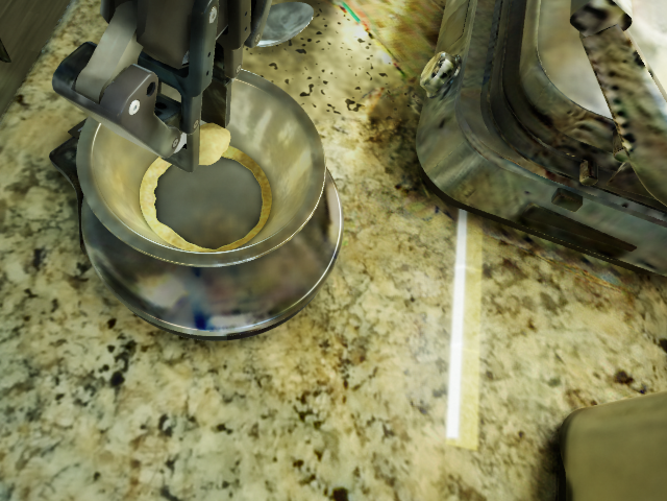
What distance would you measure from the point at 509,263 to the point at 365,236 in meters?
0.12

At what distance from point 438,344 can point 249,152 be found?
189 millimetres

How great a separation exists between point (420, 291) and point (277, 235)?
0.14m

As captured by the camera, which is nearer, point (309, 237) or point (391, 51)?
point (309, 237)

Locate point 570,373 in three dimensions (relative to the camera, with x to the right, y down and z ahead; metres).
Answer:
(0.172, 0.089, 0.375)

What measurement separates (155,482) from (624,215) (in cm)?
35.5

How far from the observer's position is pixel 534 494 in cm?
33.1

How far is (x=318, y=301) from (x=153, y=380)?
0.390 feet

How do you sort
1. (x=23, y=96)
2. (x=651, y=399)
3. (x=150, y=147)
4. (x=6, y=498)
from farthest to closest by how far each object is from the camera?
(x=23, y=96)
(x=651, y=399)
(x=6, y=498)
(x=150, y=147)

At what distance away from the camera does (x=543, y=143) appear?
1.095 feet

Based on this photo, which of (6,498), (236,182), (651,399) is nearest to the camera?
(6,498)

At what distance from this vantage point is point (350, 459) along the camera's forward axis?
31.4 centimetres

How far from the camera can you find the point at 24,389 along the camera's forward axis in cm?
28.9

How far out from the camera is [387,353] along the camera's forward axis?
1.145ft

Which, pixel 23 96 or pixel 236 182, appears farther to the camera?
pixel 23 96

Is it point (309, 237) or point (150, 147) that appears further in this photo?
point (309, 237)

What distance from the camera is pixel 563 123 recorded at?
317 mm

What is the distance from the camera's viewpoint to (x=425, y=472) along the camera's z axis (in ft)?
1.05

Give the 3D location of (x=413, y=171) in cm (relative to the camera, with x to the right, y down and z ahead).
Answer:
(6.6, -6.5, 42.1)

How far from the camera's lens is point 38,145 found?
355mm

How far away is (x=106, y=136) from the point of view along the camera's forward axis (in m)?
0.29

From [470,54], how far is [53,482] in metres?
0.39

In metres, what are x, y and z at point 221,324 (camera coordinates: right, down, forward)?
(-0.067, 0.044, 0.298)
